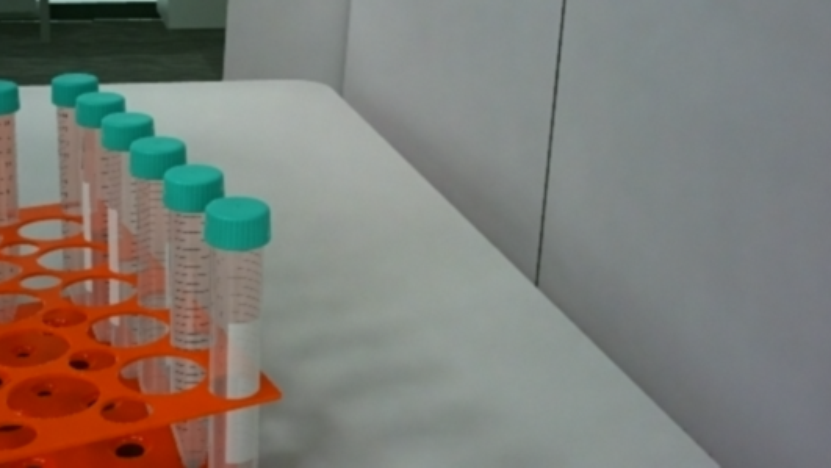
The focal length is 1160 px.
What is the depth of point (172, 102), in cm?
95.3
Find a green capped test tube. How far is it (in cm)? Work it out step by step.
Location: (229, 270)
Endpoints: (210, 322), (260, 322)
Span in pixels = 260 - 210 = 50 px
Physical span ≈ 1.6 cm
Depth = focal length · physical span / span in pixels = 1160 · 1.6 / 50 = 37.1 cm
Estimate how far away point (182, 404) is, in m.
0.368
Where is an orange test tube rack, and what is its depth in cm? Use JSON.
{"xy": [44, 442], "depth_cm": 34.4}
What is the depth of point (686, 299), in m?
0.508
